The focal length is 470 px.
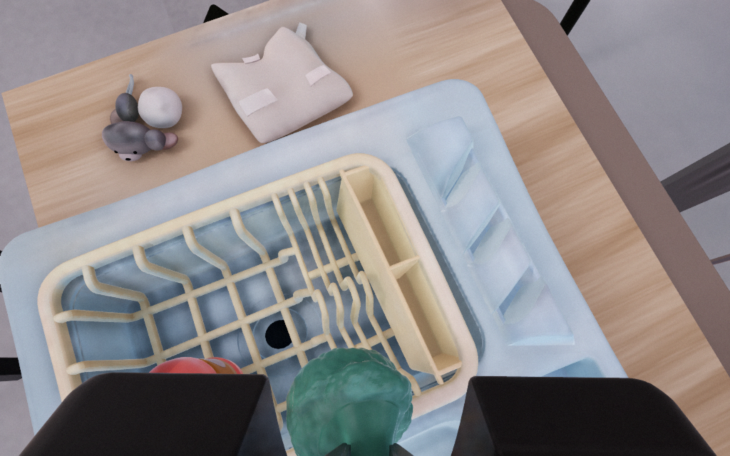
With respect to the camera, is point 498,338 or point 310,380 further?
point 498,338

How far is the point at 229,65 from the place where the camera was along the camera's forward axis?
0.346 m

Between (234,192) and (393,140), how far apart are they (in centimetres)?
9.0

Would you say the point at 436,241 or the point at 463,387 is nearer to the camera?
the point at 463,387

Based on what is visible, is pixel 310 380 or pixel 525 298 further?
pixel 525 298

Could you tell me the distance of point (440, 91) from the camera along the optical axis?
264mm

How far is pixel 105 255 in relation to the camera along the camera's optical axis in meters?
0.227

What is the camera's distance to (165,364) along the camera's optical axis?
0.653ft

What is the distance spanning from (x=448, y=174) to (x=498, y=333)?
0.082 meters

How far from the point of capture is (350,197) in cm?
24.1

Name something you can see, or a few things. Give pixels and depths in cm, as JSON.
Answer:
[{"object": "yellow dish rack", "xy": [424, 288], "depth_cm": 24.2}]

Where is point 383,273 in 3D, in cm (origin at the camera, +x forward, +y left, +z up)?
(23.5, -0.9, -2.3)

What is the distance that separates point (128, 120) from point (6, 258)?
13.7cm

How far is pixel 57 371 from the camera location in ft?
0.699

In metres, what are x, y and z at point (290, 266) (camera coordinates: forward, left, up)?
(0.291, 0.046, -0.024)

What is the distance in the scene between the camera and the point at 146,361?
0.265 m

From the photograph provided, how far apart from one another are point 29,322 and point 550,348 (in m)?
0.254

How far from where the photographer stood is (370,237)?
0.767 ft
